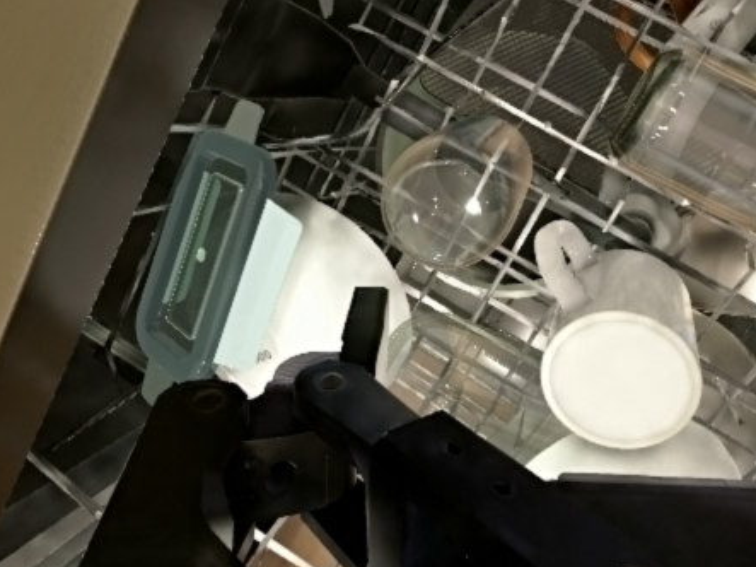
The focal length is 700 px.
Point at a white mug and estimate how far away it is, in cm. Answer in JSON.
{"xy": [611, 327], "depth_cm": 36.2}
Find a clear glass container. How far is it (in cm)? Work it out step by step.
Position in the image: (463, 202)
Edge pixels: (412, 143), (506, 237)
Apparent size = √((506 − 412)² + (237 − 143)²) = 133 px
Physical size ≈ 6.8 cm
Distance = focal length × physical size ÷ apparent size = 700 × 6.8 ÷ 133 = 35.8 cm
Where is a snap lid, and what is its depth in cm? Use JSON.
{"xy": [185, 320], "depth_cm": 41.5}
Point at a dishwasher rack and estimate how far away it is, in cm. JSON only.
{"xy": [272, 50], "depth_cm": 44.5}
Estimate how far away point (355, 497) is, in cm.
12.1
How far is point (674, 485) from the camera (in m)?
0.10
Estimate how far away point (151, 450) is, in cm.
9.7
